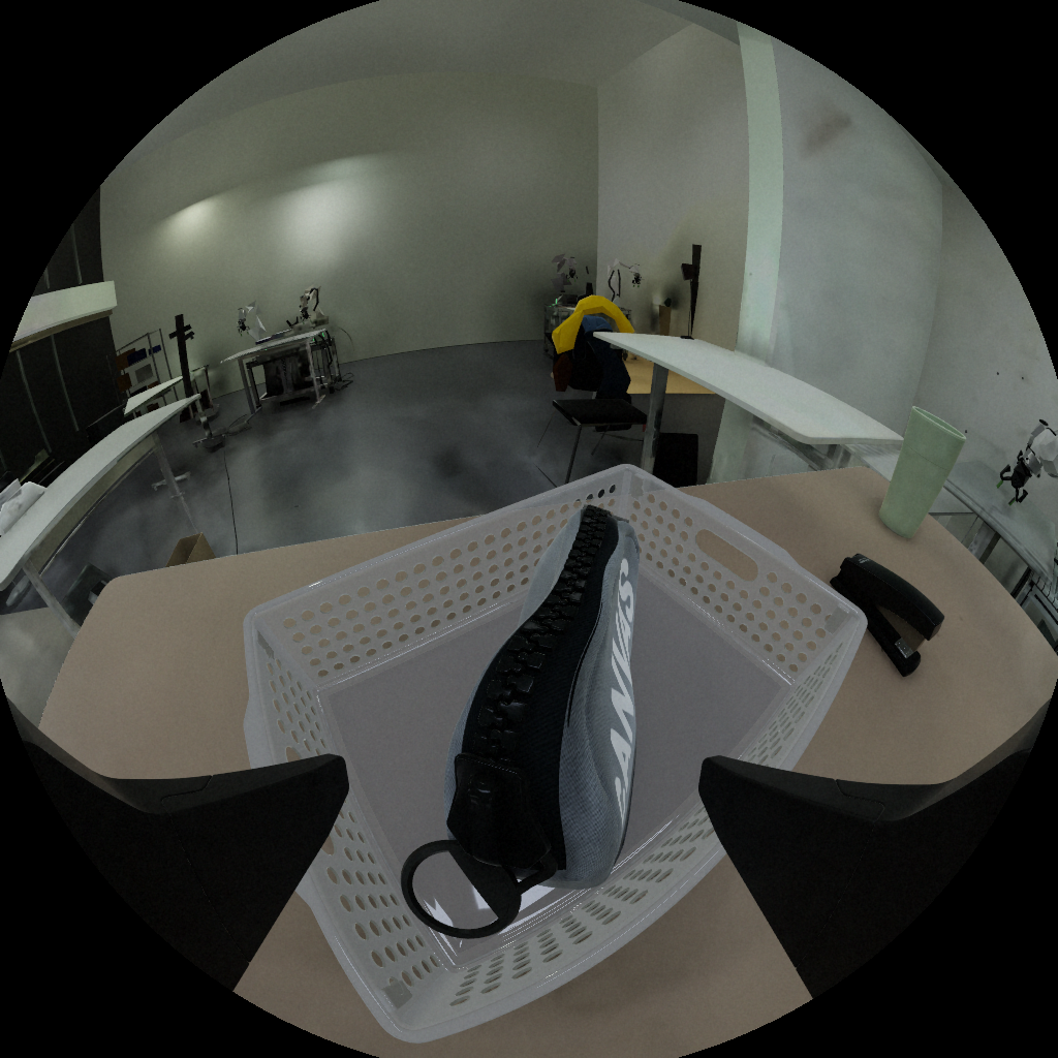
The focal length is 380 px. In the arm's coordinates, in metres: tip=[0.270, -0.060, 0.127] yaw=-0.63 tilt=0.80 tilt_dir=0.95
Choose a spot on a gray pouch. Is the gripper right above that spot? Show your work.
Gray pouch: at (507, 787)
Spot straight below the gripper: (524, 813)
Error right in the image ≈ -0.004 m
Error up in the image ≈ 0.008 m
Image right, in the arm's axes = (cos(yaw), sin(yaw)) = (cos(-0.63), sin(-0.63)) = (0.808, -0.589)
Image up, in the arm's axes = (-sin(yaw), cos(yaw)) = (0.589, 0.808)
Move = error right · image right + error up · image up = -0.004 · (0.808, -0.589) + 0.008 · (0.589, 0.808) = (0.001, 0.009) m
Target = tip + move = (0.270, -0.060) + (0.001, 0.009) = (0.271, -0.051) m
Distance to move = √(0.001² + 0.009²) = 0.009 m
Lined up (within 0.02 m)? 0.009 < 0.02, so yes
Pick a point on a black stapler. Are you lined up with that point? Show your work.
Black stapler: at (912, 617)
Spot straight below the gripper: (524, 813)
Error right in the image ≈ 0.303 m
Error up in the image ≈ 0.084 m
Image right, in the arm's axes = (cos(yaw), sin(yaw)) = (cos(-0.63), sin(-0.63)) = (0.808, -0.589)
Image up, in the arm's axes = (-sin(yaw), cos(yaw)) = (0.589, 0.808)
Move = error right · image right + error up · image up = 0.303 · (0.808, -0.589) + 0.084 · (0.589, 0.808) = (0.294, -0.111) m
Target = tip + move = (0.270, -0.060) + (0.294, -0.111) = (0.564, -0.171) m
Distance to move = √(0.294² + (-0.111)²) = 0.314 m
Lined up (within 0.02 m)? 0.314 ≥ 0.02, so no
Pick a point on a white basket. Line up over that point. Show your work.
White basket: at (698, 656)
Spot straight below the gripper: (524, 813)
Error right in the image ≈ 0.116 m
Error up in the image ≈ 0.111 m
Image right, in the arm's axes = (cos(yaw), sin(yaw)) = (cos(-0.63), sin(-0.63)) = (0.808, -0.589)
Image up, in the arm's axes = (-sin(yaw), cos(yaw)) = (0.589, 0.808)
Move = error right · image right + error up · image up = 0.116 · (0.808, -0.589) + 0.111 · (0.589, 0.808) = (0.159, 0.021) m
Target = tip + move = (0.270, -0.060) + (0.159, 0.021) = (0.429, -0.039) m
Distance to move = √(0.159² + 0.021²) = 0.160 m
Lined up to begin with (within 0.02 m)? 0.160 ≥ 0.02, so no
